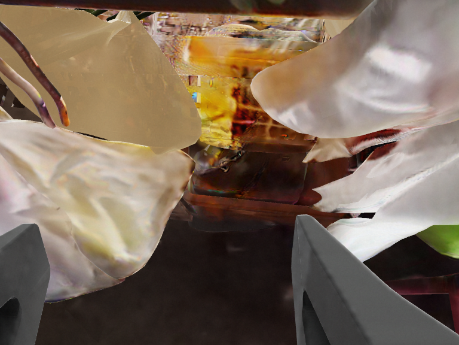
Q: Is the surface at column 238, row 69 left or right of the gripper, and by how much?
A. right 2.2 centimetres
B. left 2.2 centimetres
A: A
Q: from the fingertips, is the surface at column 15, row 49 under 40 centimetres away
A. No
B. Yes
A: B
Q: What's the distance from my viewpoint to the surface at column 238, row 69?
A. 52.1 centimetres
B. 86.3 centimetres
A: A
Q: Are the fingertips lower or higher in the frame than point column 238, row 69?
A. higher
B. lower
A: B
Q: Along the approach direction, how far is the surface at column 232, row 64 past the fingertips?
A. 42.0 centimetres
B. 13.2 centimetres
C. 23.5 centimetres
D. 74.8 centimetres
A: A
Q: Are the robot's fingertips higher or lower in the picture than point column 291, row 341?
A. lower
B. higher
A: B
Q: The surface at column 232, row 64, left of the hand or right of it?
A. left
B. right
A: B
